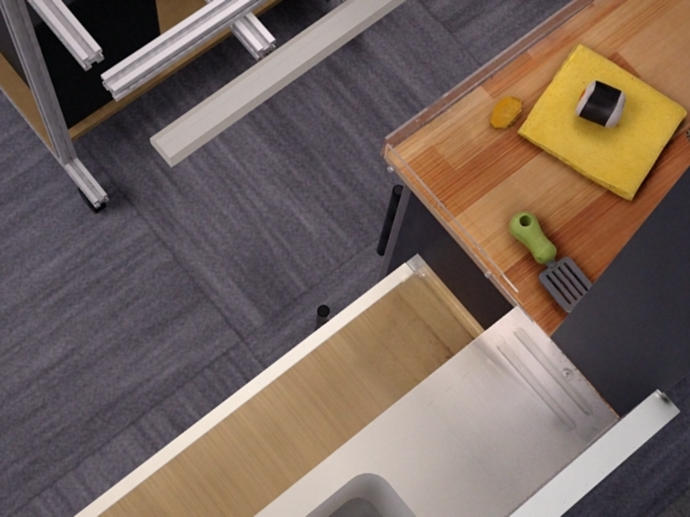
**Question:** Find the real distance, not the image one, between the white panel located at x=387, y=283 and the surface at x=260, y=183. Reply in plain English.
**Answer:** roughly 58 centimetres

**Question:** Not the pixel distance, the real one: how far is the surface at x=162, y=337 from the surface at x=306, y=260? Reply in plain English.
**Answer:** I get 21 centimetres.

**Question:** Tell me the distance between the surface at x=545, y=174 and the surface at x=11, y=246. Reply in plain English.
**Answer:** It's about 83 centimetres.

**Question:** Tell me the distance from the viewpoint to the white panel located at x=387, y=283. Reply in plain English.
**Answer:** It's roughly 113 centimetres from the lens.

**Question:** How far from the surface at x=155, y=187 is the surface at x=365, y=36? Reply in plain English.
**Answer:** Around 37 centimetres.

**Question:** Compute the depth of the surface at x=162, y=337 in camera coordinates. Reply in plain English.
**Answer:** Roughly 159 centimetres.

**Question:** Verify: the surface at x=545, y=174 has smaller depth from the camera than the surface at x=260, y=183. Answer yes or no.
**Answer:** yes

**Question:** What's the z-distance of the surface at x=155, y=187 from the camera? Reply in plain English.
**Answer:** Roughly 166 centimetres.

